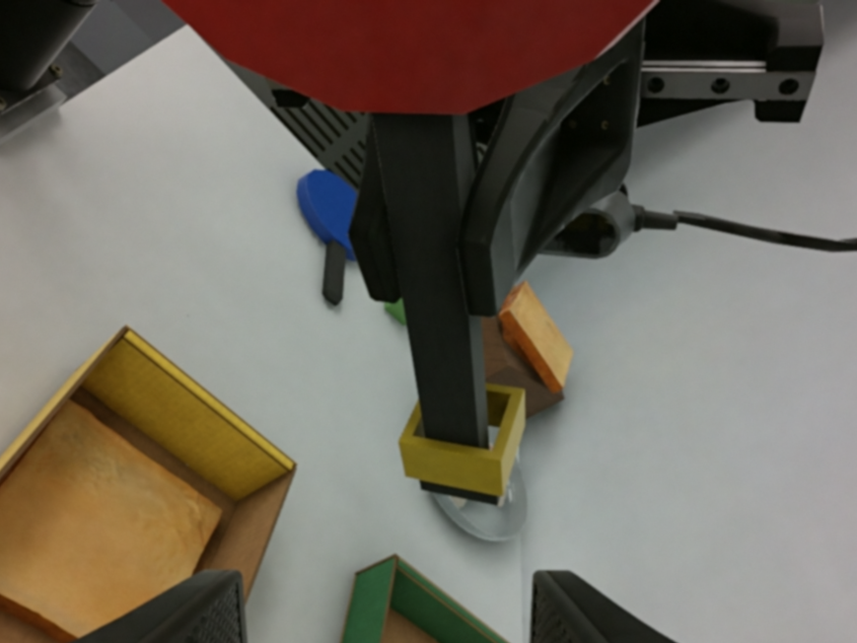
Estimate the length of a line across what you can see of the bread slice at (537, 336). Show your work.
Actual span ≈ 11.8 cm
Edge pixels: (510, 296), (565, 377)
Apparent span = √((565 - 510)² + (377 - 296)²) = 98 px
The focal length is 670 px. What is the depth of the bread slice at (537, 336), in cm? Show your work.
Depth = focal length · actual span / apparent span = 670 · 11.8 / 98 = 80.7 cm
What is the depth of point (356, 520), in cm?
55.2
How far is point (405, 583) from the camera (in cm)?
50.9
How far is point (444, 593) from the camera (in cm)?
52.3
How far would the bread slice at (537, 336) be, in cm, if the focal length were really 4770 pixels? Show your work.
Depth = focal length · actual span / apparent span = 4770 · 11.8 / 98 = 574.3 cm
